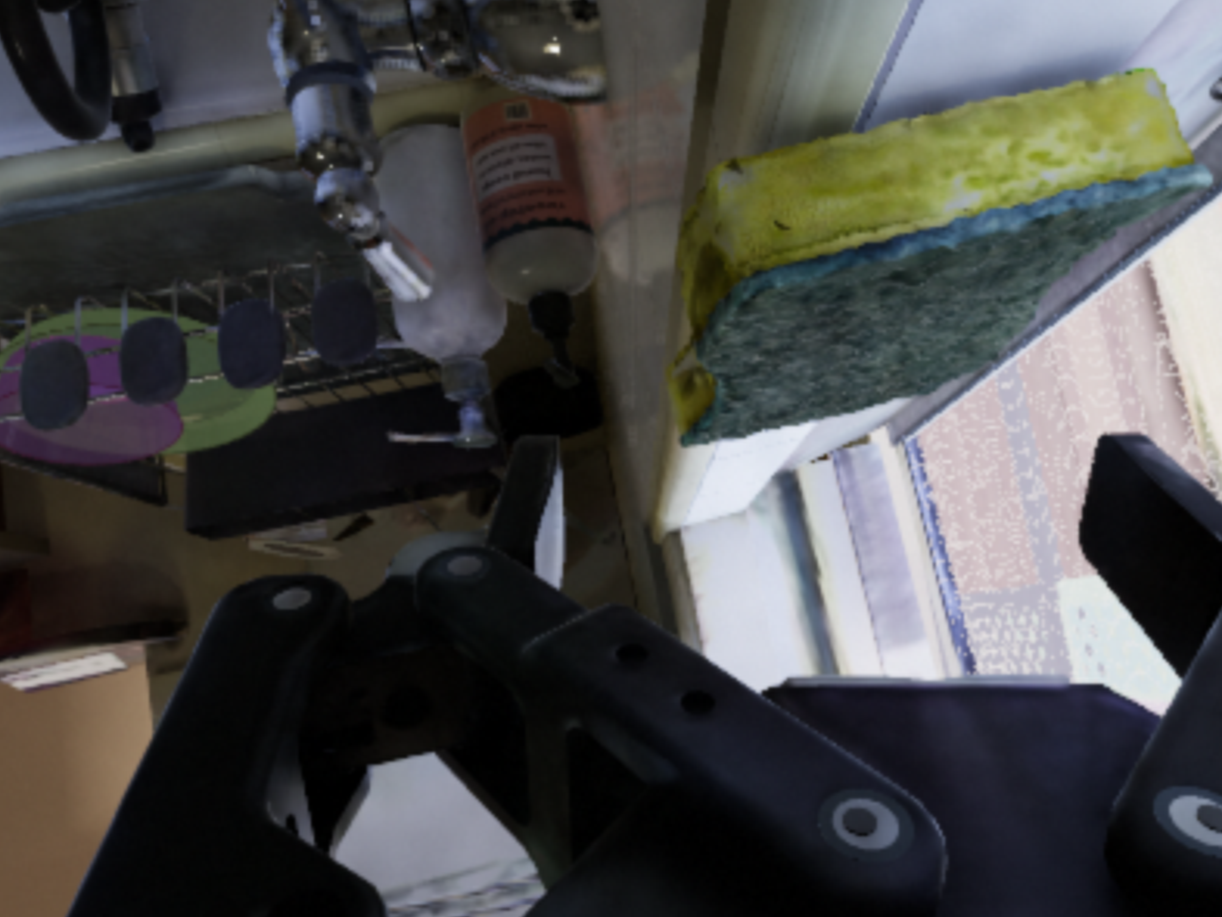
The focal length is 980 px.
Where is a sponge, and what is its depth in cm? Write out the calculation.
Pixel: (890, 296)
Opposite edges: (687, 310), (1206, 188)
Size in pixels = sqrt((1206 - 687)^2 + (310 - 188)^2) = 533 px
Actual size ≈ 7.8 cm
Distance = focal length * actual size / size in pixels = 980 * 7.8 / 533 = 14.3 cm
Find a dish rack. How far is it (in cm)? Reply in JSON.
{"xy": [157, 237], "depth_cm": 64.7}
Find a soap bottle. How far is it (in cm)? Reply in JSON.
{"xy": [517, 135], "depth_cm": 57.8}
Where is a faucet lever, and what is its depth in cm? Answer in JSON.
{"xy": [396, 271], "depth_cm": 35.0}
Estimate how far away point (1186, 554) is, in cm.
13.0
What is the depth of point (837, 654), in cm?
65.3
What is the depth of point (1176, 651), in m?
0.13
